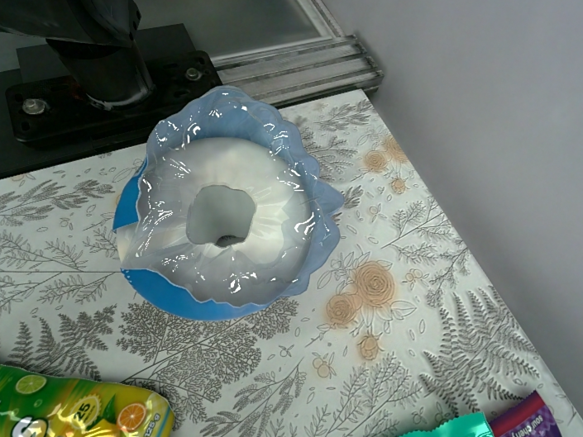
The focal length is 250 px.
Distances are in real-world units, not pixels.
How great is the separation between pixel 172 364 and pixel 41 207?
0.183 m

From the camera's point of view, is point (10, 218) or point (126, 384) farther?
point (10, 218)

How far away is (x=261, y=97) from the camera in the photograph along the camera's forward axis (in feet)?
1.054

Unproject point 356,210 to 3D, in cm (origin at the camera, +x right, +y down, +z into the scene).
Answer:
(7.0, -0.9, 26.9)

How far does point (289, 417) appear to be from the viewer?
19.8 centimetres

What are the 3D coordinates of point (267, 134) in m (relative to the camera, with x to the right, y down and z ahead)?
(-0.014, -0.052, 0.154)

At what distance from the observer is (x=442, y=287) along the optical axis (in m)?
0.252

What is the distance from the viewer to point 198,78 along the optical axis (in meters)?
0.284

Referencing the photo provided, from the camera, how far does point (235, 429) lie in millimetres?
191

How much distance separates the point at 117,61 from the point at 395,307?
1.080ft

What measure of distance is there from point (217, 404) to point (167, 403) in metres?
0.037

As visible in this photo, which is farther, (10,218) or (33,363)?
(10,218)

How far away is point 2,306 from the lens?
7.87 inches

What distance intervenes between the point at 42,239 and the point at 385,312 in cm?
31.2

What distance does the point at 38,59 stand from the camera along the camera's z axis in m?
0.277

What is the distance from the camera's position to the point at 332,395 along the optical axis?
0.207 metres

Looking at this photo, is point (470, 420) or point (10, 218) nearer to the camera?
point (470, 420)

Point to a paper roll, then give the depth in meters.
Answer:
(156, 223), 0.120 meters
